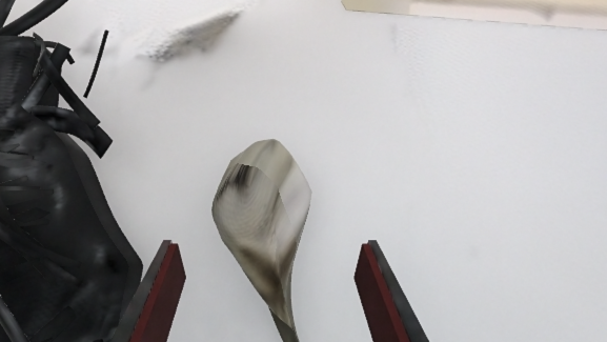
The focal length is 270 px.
The surface at (57, 243) lies ahead of the gripper tips, along the gripper axis, by 0.018 meters.
The surface at (95, 280) lies ahead of the gripper tips, along the gripper axis, by 0.006 meters.
The surface at (262, 252) lies ahead of the gripper tips, along the gripper axis, by 0.008 meters.
The planar move that aligns the end effector with the surface at (95, 280) is 0.090 meters to the left and 0.022 meters down.
